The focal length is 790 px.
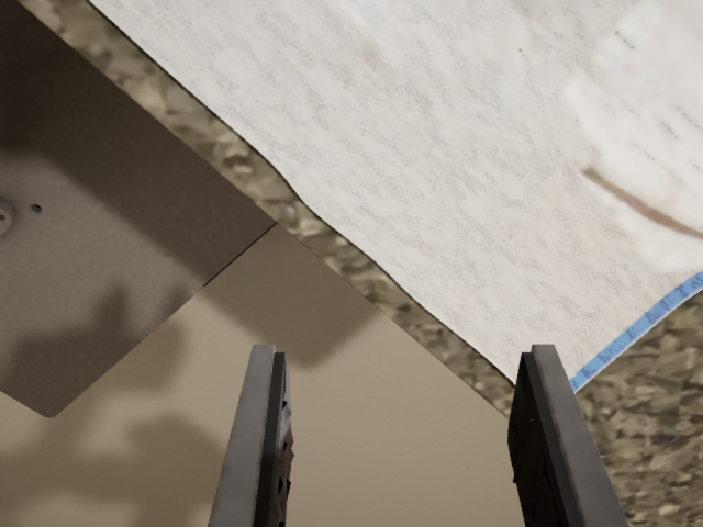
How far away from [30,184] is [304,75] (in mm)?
619

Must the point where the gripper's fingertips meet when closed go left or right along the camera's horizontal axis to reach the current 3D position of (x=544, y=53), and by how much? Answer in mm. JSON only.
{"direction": "right", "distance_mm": 43}

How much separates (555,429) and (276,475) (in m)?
0.04

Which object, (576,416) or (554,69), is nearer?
(576,416)

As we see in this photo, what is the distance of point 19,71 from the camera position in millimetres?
694

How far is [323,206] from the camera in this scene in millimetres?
243

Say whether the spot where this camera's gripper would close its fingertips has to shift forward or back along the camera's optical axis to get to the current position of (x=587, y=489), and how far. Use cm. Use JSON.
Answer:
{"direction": "back", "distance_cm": 3.3}

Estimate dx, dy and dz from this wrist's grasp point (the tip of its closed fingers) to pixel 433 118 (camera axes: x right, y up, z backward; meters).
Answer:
(0.014, 0.067, -0.075)

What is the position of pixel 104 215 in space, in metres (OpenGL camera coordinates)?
(-0.245, 0.047, -0.780)

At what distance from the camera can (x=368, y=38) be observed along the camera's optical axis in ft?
0.69

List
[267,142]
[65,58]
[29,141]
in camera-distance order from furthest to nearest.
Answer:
1. [29,141]
2. [65,58]
3. [267,142]

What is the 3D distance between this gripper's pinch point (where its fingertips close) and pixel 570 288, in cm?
12.6

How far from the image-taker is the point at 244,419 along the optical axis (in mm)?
127

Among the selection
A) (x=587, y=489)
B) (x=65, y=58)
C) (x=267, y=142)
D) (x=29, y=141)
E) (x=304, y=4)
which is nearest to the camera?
(x=587, y=489)

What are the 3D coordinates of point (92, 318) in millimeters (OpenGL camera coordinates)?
(-281, -60, -855)

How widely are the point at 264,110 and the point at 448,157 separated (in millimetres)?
55

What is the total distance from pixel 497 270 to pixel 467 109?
0.191 feet

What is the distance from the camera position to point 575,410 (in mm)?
129

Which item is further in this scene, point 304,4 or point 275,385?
point 304,4

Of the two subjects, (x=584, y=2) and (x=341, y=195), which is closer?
(x=584, y=2)

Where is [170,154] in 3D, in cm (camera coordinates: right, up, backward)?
(-17.0, 10.3, -74.1)

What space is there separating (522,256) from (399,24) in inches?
3.36

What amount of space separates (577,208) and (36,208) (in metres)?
0.67

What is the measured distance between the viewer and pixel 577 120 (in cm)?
22.4

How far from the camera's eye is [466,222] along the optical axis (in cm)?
24.4

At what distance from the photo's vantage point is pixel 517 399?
0.473 ft

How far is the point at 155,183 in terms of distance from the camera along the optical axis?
759mm
